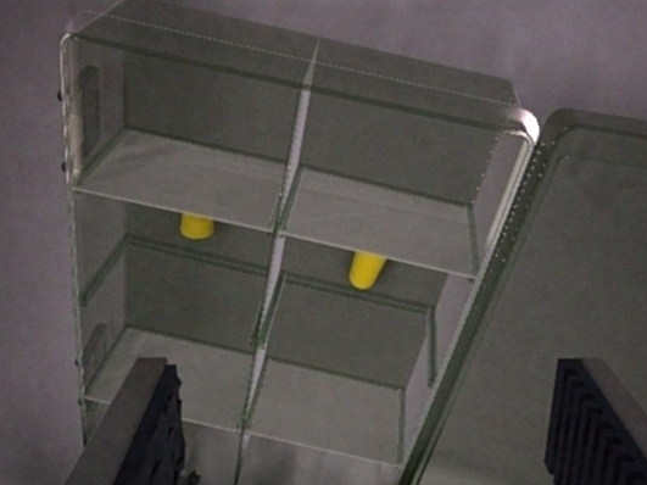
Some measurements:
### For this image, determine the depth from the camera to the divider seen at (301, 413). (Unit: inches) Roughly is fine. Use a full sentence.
The divider seen at (301, 413) sits 11 inches from the camera.

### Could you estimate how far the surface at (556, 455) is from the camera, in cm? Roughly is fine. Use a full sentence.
The estimated depth of the surface at (556, 455) from the camera is 13 centimeters.

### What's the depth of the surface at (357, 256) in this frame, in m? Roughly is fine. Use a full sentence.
The surface at (357, 256) is at a depth of 0.24 meters.

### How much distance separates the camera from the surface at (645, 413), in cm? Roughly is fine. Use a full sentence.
Relative to the camera, the surface at (645, 413) sits at a depth of 11 centimeters.

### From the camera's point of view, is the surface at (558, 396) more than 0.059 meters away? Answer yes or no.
yes

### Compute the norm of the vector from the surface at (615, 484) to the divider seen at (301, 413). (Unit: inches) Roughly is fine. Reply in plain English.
Straight-line distance, the surface at (615, 484) to the divider seen at (301, 413): 7 inches.

